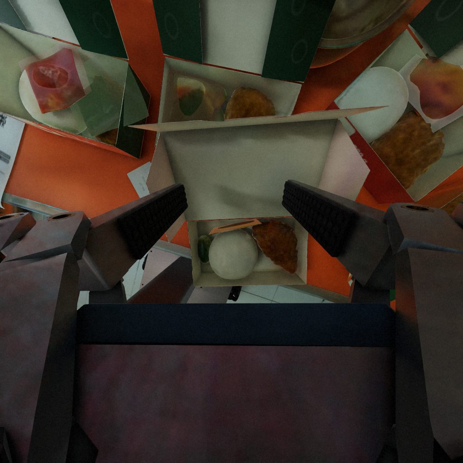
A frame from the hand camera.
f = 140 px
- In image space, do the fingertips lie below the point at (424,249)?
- No.
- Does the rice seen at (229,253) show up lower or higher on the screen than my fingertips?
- The rice seen at (229,253) is lower in the 2D image.
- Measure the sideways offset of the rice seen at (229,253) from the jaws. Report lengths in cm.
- My estimate is 0.7 cm left.
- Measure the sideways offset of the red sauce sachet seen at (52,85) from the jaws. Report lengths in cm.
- My estimate is 24.6 cm left.
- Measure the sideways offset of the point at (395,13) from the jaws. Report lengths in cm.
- My estimate is 16.2 cm right.
